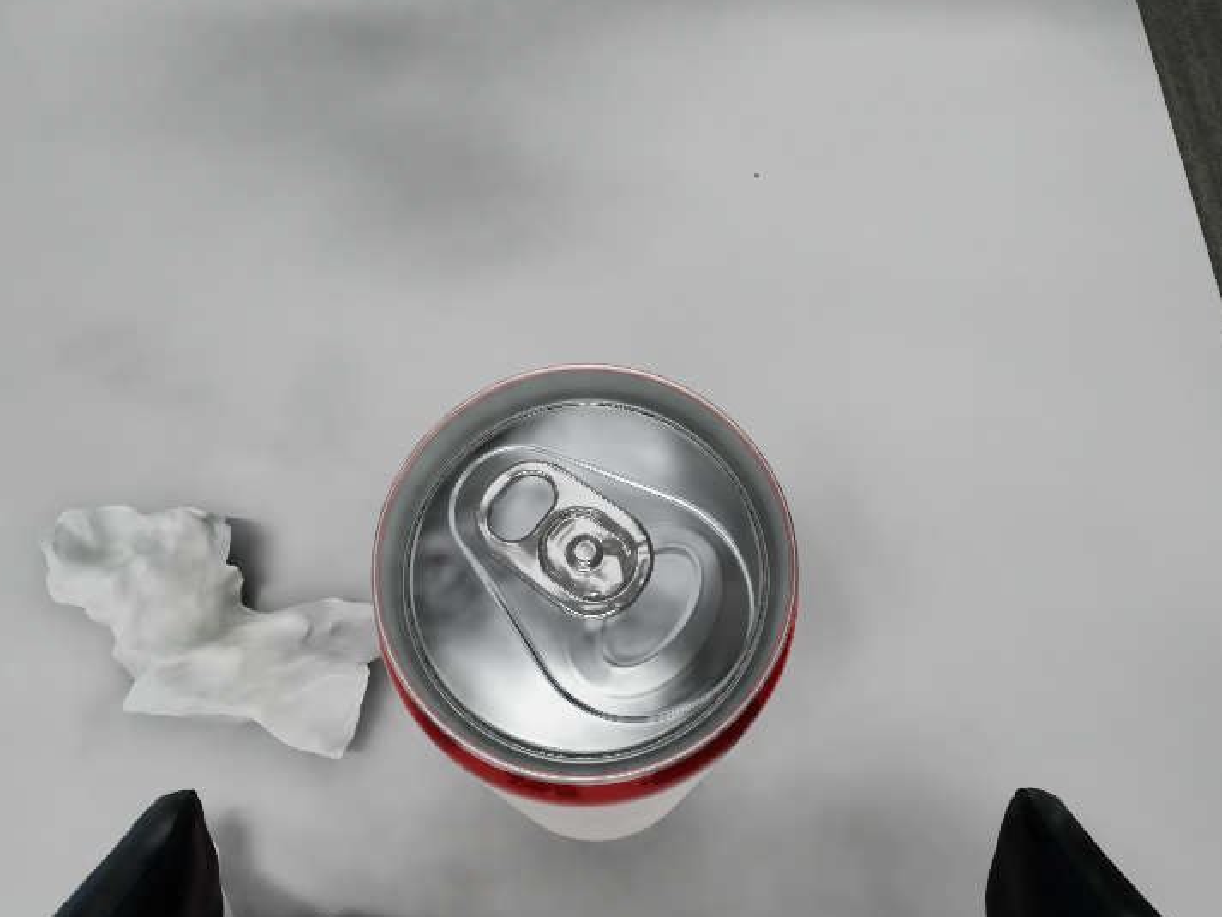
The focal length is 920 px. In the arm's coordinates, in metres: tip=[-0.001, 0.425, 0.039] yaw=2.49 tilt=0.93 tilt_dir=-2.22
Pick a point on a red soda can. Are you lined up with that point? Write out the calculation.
Red soda can: at (581, 599)
Where the gripper would land if it went straight down: (605, 857)
Error right in the image ≈ -0.003 m
Error up in the image ≈ 0.025 m
Image right, in the arm's axes = (cos(yaw), sin(yaw)) = (cos(2.49), sin(2.49)) = (-0.795, 0.606)
Image up, in the arm's axes = (-sin(yaw), cos(yaw)) = (-0.606, -0.795)
Move = error right × image right + error up × image up = -0.003 × (-0.795, 0.606) + 0.025 × (-0.606, -0.795) = (-0.013, -0.022) m
Target = tip + move = (-0.001, 0.425) + (-0.013, -0.022) = (-0.014, 0.403) m
Distance to move = √((-0.013)² + (-0.022)²) = 0.026 m
Lined up (within 0.02 m)? 0.026 ≥ 0.02, so no
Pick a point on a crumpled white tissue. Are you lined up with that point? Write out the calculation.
Crumpled white tissue: at (127, 559)
Where the gripper would land if it went straight down: (605, 857)
Error right in the image ≈ -0.120 m
Error up in the image ≈ 0.065 m
Image right, in the arm's axes = (cos(yaw), sin(yaw)) = (cos(2.49), sin(2.49)) = (-0.795, 0.606)
Image up, in the arm's axes = (-sin(yaw), cos(yaw)) = (-0.606, -0.795)
Move = error right × image right + error up × image up = -0.120 × (-0.795, 0.606) + 0.065 × (-0.606, -0.795) = (0.056, -0.124) m
Target = tip + move = (-0.001, 0.425) + (0.056, -0.124) = (0.055, 0.301) m
Distance to move = √(0.056² + (-0.124)²) = 0.136 m
Lined up (within 0.02 m)? 0.136 ≥ 0.02, so no
